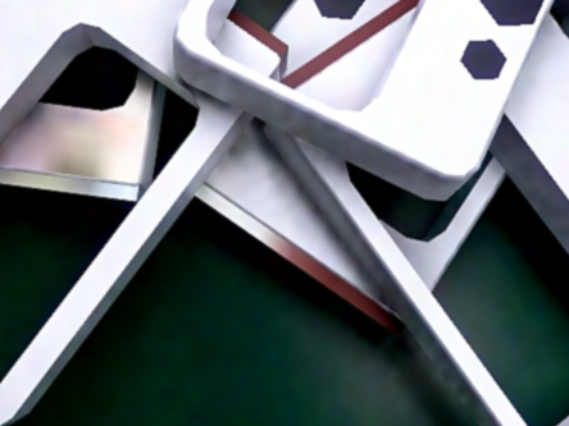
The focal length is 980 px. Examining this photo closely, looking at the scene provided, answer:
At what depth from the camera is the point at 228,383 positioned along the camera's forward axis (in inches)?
9.50

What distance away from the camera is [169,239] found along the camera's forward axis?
0.803ft

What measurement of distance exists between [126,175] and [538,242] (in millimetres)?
105

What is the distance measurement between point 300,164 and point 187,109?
0.154 feet

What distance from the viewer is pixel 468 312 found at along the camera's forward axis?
0.25 metres

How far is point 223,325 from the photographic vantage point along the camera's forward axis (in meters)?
0.24

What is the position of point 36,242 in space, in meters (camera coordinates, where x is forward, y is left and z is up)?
(0.243, 0.061, -0.007)

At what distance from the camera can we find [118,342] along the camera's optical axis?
0.24 meters

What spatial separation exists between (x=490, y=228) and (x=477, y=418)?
0.172ft

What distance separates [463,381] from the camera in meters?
0.21

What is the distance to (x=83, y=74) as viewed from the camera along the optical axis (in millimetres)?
249

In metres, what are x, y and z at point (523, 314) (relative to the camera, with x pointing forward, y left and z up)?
(0.247, -0.060, -0.025)

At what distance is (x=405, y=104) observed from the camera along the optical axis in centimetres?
18.9

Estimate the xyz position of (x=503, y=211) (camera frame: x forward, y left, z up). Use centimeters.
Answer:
(25.0, -5.6, 0.0)

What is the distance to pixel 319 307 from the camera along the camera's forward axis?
0.802ft

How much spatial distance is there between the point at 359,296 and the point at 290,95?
5.8 cm
